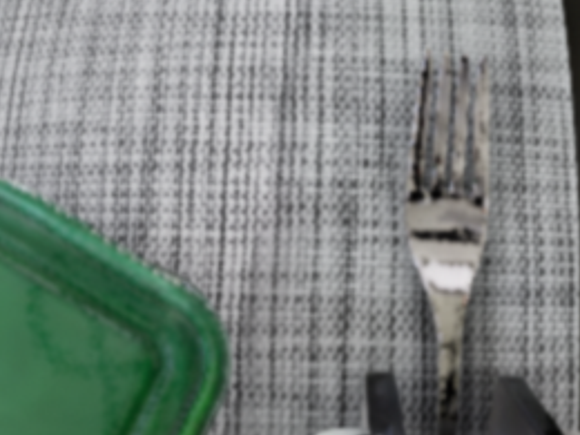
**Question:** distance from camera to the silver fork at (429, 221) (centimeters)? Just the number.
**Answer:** 17.9

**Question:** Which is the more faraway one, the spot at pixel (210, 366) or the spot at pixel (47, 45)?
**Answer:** spot at pixel (47, 45)

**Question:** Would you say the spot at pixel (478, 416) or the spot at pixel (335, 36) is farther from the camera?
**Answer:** spot at pixel (335, 36)

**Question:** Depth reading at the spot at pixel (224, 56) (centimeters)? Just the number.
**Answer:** 19.6

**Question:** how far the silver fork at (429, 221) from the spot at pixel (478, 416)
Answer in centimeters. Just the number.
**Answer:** 5.4

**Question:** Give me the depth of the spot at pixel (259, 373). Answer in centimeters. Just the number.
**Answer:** 17.4

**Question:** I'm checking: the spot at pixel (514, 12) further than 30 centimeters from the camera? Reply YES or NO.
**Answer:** NO

